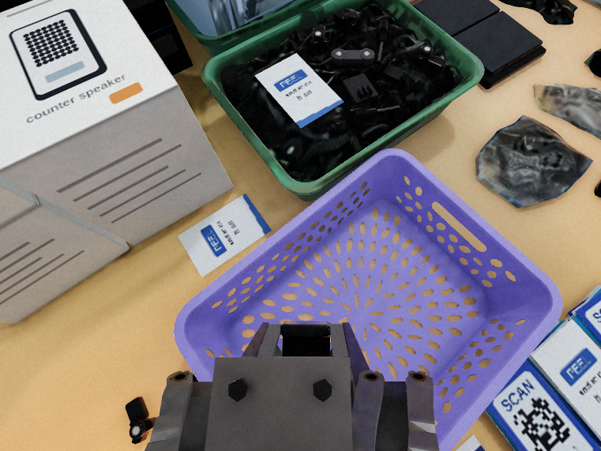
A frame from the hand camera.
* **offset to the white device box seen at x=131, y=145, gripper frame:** 0.119 m to the left / 0.121 m up / 0.025 m forward
